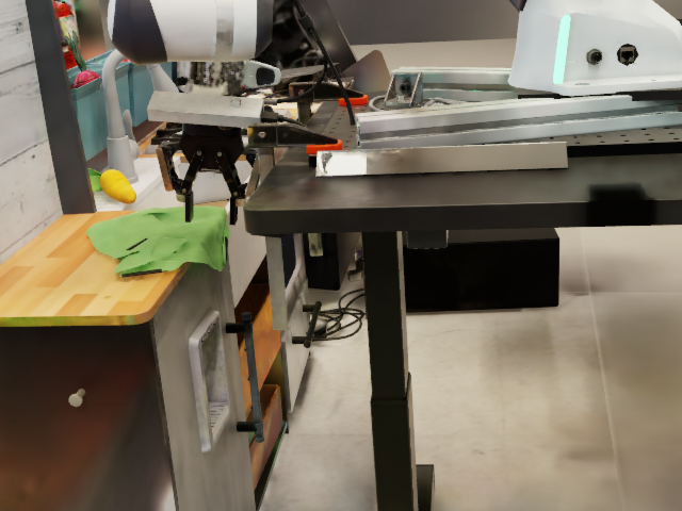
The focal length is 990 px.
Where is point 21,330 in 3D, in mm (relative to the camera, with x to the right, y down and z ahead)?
(-376, 88, 1160)

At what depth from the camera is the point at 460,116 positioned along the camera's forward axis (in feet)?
3.487

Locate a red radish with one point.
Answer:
(85, 73)

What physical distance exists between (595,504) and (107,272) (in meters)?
0.932

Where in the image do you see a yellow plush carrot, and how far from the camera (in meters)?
[119,192], 1.495 meters

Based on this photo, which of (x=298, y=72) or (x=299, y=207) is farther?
(x=298, y=72)

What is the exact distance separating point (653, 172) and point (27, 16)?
34.72 inches

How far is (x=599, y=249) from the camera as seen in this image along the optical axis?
280.1 centimetres

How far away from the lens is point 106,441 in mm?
1200

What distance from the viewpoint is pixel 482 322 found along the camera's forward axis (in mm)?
2385

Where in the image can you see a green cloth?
(177, 243)

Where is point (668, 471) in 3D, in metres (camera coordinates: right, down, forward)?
(0.578, 0.380, 1.737)

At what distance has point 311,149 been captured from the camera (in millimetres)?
1087

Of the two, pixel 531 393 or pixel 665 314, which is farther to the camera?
pixel 665 314

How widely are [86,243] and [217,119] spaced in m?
0.305

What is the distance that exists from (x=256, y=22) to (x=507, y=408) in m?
1.143

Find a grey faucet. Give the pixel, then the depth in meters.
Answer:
(108, 73), 1.561 meters

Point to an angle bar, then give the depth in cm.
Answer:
[528, 153], 101.5 cm

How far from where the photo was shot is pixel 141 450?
1199mm

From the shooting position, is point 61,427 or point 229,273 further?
point 229,273

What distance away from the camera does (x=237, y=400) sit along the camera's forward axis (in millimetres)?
1500

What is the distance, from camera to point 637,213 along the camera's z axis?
89.7cm
